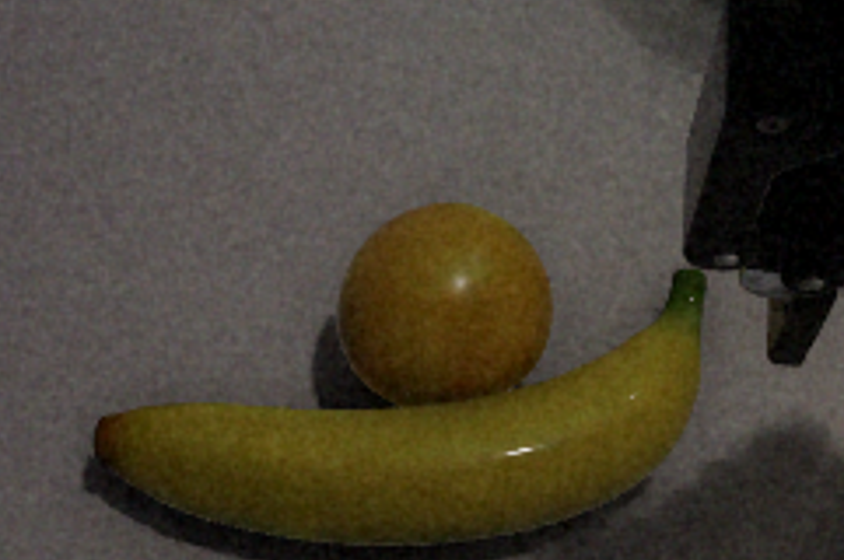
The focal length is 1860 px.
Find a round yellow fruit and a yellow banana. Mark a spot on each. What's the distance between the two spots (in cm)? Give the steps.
Round yellow fruit: at (432, 337), depth: about 50.6 cm
Yellow banana: at (611, 435), depth: about 51.4 cm
Gap across the image: about 5.6 cm
Depth gap = 51.4 - 50.6 = 0.8 cm
Straight-line distance = sqrt(gap across the image^2 + depth gap^2) = sqrt(5.6^2 + 0.8^2) = 5.7 cm
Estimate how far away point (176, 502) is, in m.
0.519
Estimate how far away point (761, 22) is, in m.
0.316
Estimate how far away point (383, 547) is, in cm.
53.6
